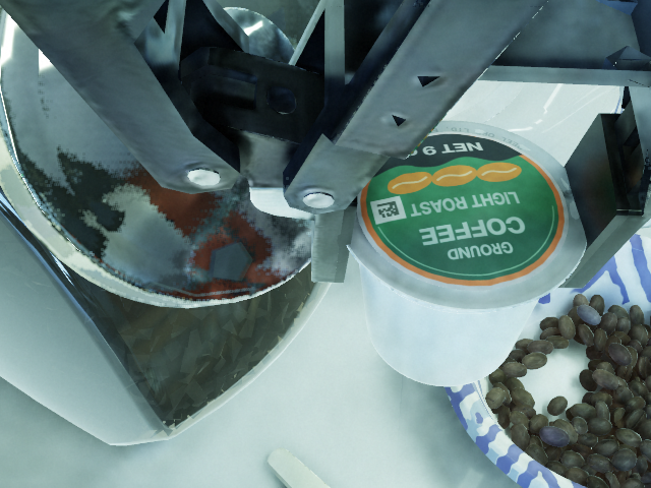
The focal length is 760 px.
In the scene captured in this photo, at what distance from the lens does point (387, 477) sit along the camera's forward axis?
321 mm

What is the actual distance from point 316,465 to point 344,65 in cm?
25.1

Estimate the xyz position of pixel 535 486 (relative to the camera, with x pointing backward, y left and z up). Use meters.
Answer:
(-0.283, -0.078, -0.090)

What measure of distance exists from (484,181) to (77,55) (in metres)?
0.09

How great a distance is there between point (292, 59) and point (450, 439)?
242 mm

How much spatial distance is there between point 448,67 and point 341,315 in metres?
0.30

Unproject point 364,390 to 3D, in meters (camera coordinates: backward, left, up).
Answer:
(-0.350, -0.018, -0.067)

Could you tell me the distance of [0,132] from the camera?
199 millimetres

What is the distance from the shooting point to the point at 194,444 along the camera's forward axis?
0.33 meters

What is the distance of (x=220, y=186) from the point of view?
0.12 m

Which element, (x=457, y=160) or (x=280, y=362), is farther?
(x=280, y=362)

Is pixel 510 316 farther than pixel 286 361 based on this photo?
No

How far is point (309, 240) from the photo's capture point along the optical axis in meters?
0.26

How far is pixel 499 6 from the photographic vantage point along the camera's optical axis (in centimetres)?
7.9

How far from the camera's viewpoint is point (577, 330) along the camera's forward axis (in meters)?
0.37

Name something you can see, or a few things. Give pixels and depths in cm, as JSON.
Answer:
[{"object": "white coffee pod", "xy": [447, 234], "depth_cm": 14.7}]

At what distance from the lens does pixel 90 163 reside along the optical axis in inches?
8.30

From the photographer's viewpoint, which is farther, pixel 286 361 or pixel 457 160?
pixel 286 361
